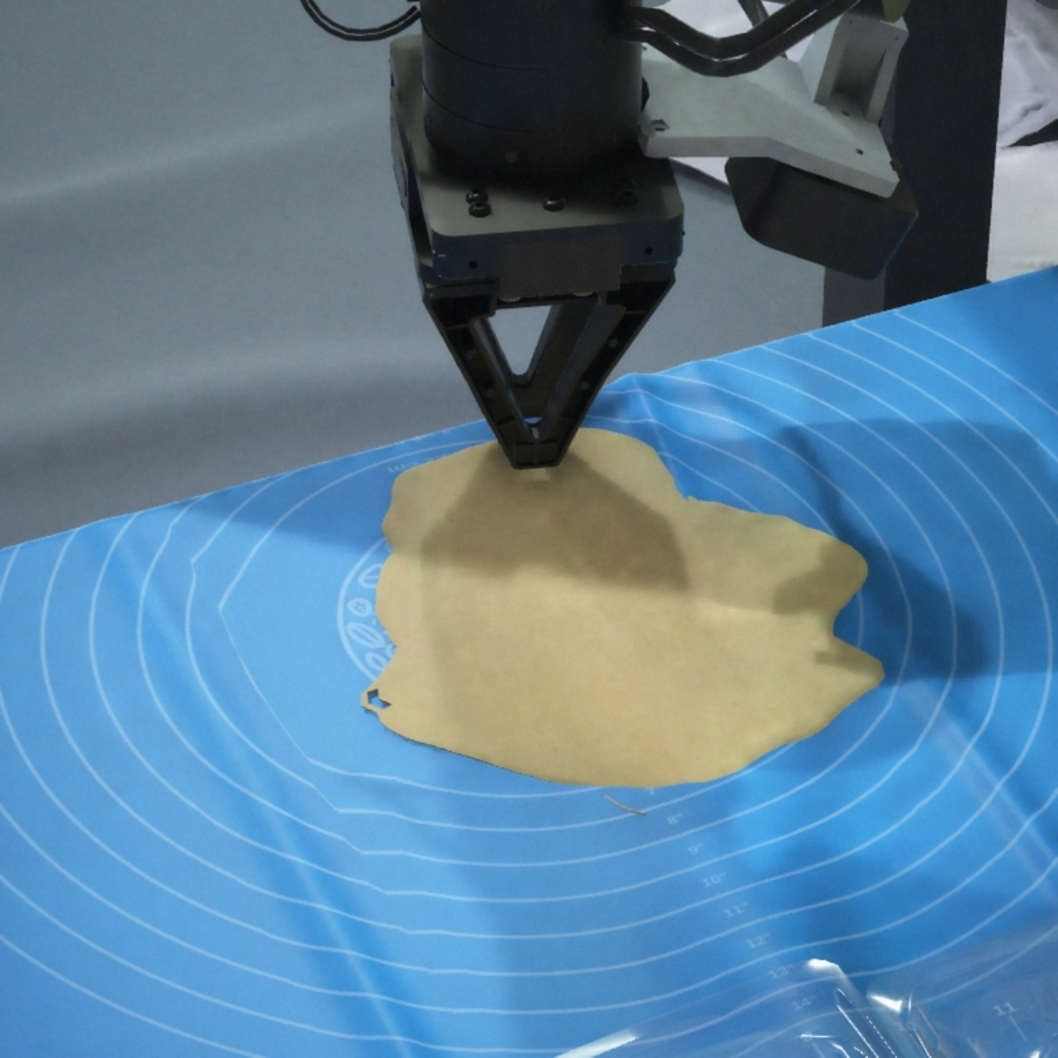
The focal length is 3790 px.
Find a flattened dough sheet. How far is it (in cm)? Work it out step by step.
Location: (517, 645)
Opposite edges: (377, 581), (835, 637)
Apparent size = √((835 − 377)² + (637 − 581)²) = 461 px
Actual size ≈ 12.3 cm
Depth = focal length × actual size ÷ apparent size = 3790 × 12.3 ÷ 461 = 101.1 cm
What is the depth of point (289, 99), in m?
1.62
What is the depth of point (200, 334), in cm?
148.4
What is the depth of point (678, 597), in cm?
100.6
